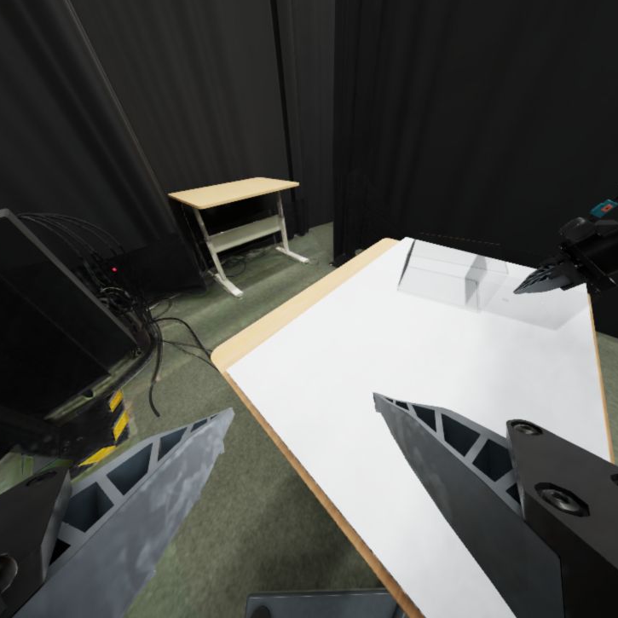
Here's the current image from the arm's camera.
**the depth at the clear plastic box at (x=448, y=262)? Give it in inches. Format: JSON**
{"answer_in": 16.2}

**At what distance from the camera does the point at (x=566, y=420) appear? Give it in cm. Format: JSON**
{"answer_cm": 28.1}

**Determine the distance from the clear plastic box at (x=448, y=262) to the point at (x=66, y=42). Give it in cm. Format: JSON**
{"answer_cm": 169.6}

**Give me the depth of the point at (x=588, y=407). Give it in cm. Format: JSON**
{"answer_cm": 29.0}

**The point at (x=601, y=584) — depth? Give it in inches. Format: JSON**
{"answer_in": 1.0}

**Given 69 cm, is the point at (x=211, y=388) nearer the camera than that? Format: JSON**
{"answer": false}

